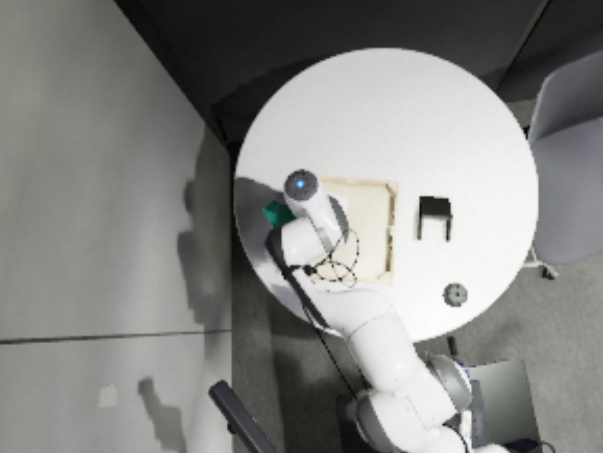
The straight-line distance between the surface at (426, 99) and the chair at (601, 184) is 2.5 feet.
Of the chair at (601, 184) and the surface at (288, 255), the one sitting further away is the chair at (601, 184).
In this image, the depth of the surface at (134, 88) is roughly 4.9 feet.
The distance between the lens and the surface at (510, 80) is 7.2 feet.
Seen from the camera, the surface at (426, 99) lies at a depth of 4.5 feet.
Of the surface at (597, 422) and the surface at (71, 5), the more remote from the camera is the surface at (597, 422).
